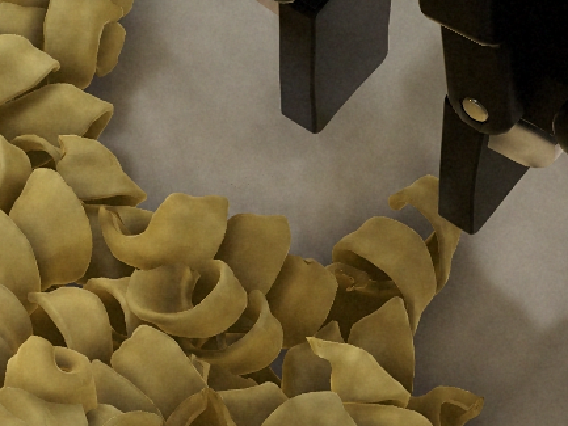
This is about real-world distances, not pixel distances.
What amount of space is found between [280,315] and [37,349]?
6.3 cm

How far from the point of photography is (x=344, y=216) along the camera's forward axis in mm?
446

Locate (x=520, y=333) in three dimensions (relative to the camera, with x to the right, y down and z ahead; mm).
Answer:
(41, 21, 436)

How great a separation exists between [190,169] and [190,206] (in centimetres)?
4.3

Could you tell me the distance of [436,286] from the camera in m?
0.43

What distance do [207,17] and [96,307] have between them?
0.299 ft

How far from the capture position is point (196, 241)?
40.5 cm

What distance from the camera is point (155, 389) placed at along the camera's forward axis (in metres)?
0.39

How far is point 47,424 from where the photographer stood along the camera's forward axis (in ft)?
1.17

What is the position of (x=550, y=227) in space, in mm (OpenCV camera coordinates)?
(48, 3, 448)

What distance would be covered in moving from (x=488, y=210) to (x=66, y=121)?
0.08 meters

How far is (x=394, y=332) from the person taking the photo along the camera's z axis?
0.41m

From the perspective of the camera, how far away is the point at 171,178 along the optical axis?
44.8cm

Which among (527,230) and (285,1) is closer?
(285,1)

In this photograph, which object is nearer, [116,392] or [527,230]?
[116,392]

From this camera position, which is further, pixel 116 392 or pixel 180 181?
pixel 180 181

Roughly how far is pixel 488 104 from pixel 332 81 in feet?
0.17

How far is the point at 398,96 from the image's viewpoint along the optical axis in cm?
46.2

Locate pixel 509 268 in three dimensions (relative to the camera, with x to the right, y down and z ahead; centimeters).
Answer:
(4.0, 1.0, 44.3)

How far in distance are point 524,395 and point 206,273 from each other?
0.204ft

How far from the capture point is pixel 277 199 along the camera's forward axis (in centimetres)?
44.7
